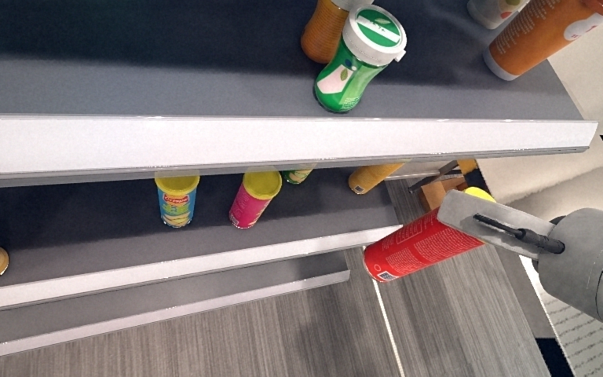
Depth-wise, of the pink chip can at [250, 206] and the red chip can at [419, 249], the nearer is the red chip can.
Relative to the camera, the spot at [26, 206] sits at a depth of 62.6 centimetres.
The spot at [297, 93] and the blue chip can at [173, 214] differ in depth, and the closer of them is the spot at [297, 93].
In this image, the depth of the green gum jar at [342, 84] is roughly 29.0 centimetres.
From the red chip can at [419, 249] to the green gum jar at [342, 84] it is 26.2 centimetres.
